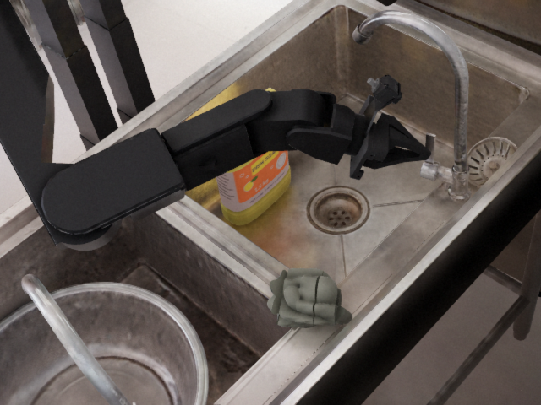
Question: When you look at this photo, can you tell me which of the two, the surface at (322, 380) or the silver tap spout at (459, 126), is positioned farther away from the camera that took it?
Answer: The silver tap spout at (459, 126).

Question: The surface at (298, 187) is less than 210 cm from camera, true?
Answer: Yes.

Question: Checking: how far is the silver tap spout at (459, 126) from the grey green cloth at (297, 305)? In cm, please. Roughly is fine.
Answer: About 31 cm.

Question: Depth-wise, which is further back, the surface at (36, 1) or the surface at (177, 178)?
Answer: The surface at (36, 1).

